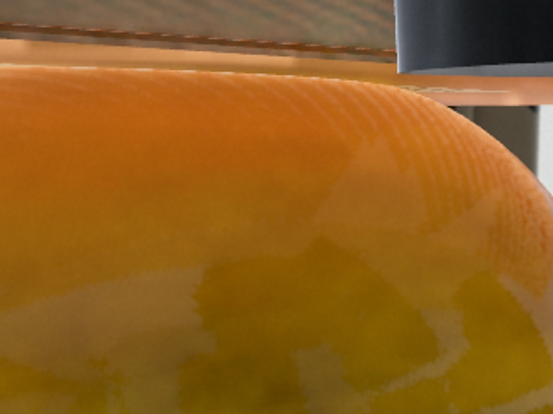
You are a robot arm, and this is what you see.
depth to pixel x=231, y=354 (mm): 83
camera range to pixel x=165, y=368 (mm): 82
pixel x=288, y=336 depth (mm): 84
measured depth of pixel x=309, y=118 (mm): 97
excess range of pixel x=290, y=197 relative to pixel x=432, y=2 (mm): 43
